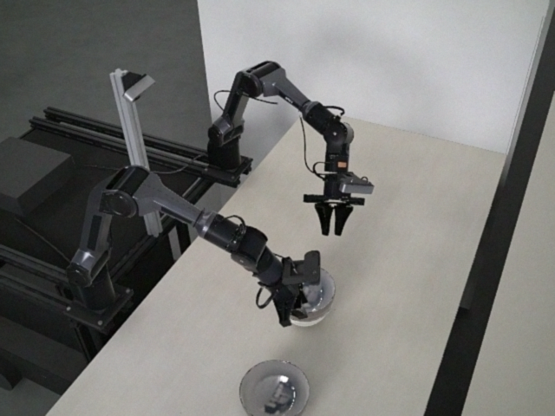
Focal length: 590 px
Looking at the spot at (218,54) and the spot at (321,375), the camera sits closer to the spot at (321,375).
Looking at the spot at (400,193) and the spot at (420,273), the camera sits closer to the spot at (420,273).
Looking at the spot at (312,179) and the grey bowl at (284,397), the camera sits closer to the grey bowl at (284,397).
The real-world distance between the spot at (400,193) and the grey bowl at (284,397) is approximately 0.75 m.
In camera coordinates, the spot at (191,308) has a depth of 1.44 m.
In the real scene, the spot at (321,375) and the spot at (312,179) are separated by 0.69 m, point to point.
